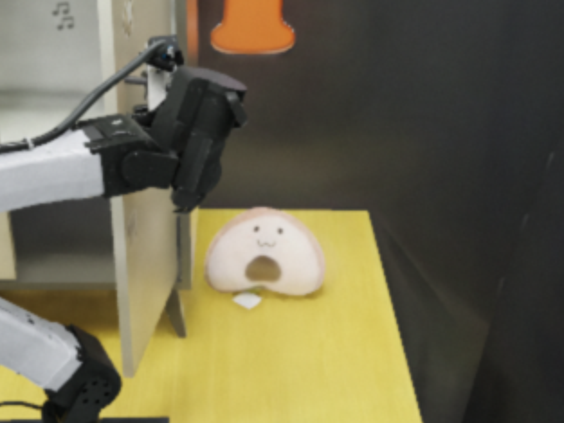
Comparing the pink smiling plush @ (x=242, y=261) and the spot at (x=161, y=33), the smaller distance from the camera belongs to the spot at (x=161, y=33).
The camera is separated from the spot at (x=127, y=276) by 3.9 feet.
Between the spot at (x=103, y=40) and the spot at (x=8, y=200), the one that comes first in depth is the spot at (x=8, y=200).
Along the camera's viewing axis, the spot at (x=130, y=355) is 4.2 feet out.
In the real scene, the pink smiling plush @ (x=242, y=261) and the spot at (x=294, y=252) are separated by 0.3 feet, point to point.
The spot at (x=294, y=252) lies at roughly 5.4 feet from the camera.
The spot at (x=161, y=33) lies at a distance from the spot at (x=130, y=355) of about 1.5 feet.
